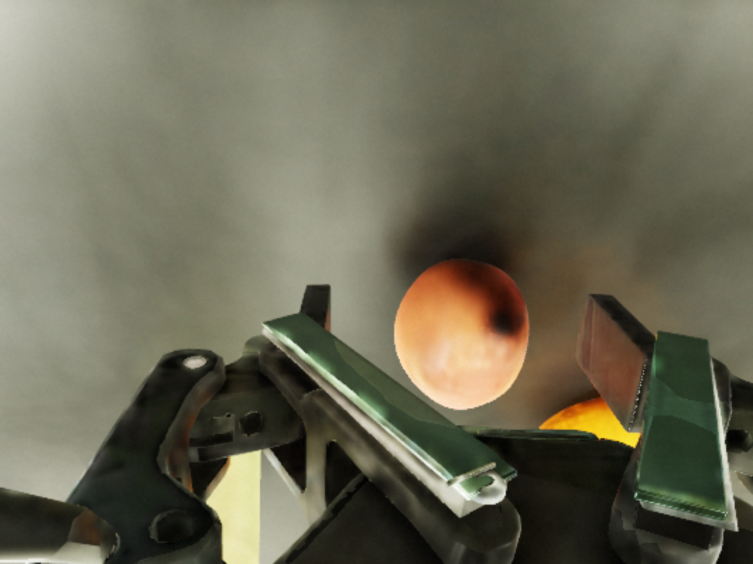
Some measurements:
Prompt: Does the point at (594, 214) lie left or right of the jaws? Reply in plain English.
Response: My answer: right.

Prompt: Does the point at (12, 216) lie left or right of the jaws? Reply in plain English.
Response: My answer: left.

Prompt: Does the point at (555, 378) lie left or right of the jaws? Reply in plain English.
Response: My answer: right.

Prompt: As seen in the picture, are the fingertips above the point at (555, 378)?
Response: Yes.

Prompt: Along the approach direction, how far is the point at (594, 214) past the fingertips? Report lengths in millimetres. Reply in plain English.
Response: The point at (594, 214): 11 millimetres.

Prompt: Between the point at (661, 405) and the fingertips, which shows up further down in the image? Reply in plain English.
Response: The point at (661, 405) is further down in the image.

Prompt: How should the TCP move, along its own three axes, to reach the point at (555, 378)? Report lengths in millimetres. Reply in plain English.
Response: Go 53 millimetres to the right, 53 millimetres down and 43 millimetres forward.

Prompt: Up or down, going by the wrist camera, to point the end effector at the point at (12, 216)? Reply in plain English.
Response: Looks like up.

